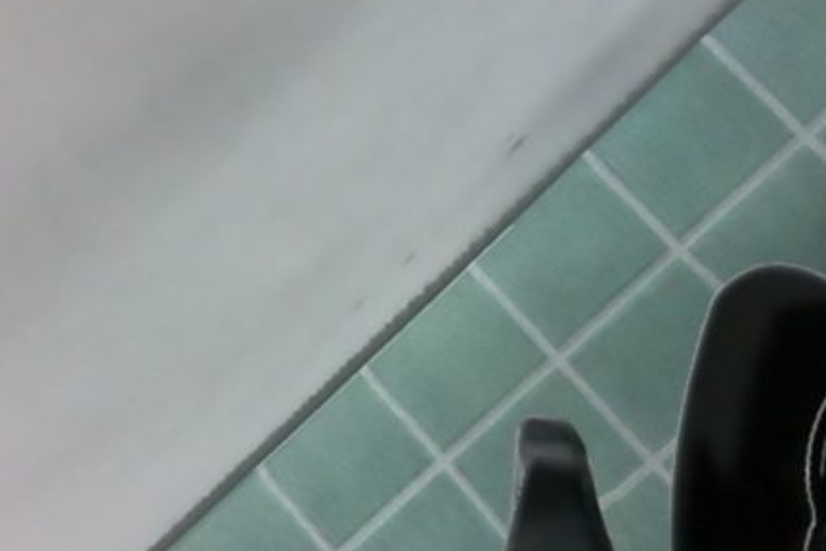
Measured sideways from the fingers, the position of pixel <27, 404> is 11 cm left.
The approach-axis offset between the TCP and pixel <27, 404> is 4 cm.
